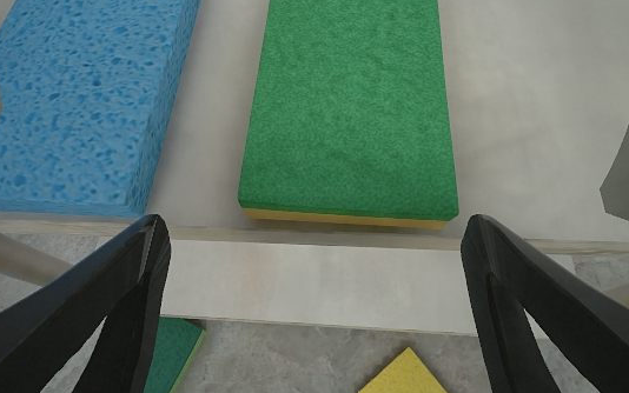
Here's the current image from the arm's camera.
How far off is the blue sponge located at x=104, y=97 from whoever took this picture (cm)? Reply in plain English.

Seen from the camera, the blue sponge located at x=104, y=97 lies at a depth of 14.8 centimeters.

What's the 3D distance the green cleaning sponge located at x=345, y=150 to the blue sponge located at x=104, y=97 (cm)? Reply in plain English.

Measured point to point, the green cleaning sponge located at x=345, y=150 and the blue sponge located at x=104, y=97 are 9.3 centimeters apart.

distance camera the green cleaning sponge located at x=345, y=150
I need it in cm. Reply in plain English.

From the viewpoint of this photo, the green cleaning sponge located at x=345, y=150 is 13.1 centimeters away.

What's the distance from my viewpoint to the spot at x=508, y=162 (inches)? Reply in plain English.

The camera is separated from the spot at x=508, y=162 by 5.9 inches.

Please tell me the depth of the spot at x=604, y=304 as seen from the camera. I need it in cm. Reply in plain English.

Measured from the camera, the spot at x=604, y=304 is 6.9 centimeters away.

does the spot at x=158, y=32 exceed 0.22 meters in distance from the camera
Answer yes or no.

No.

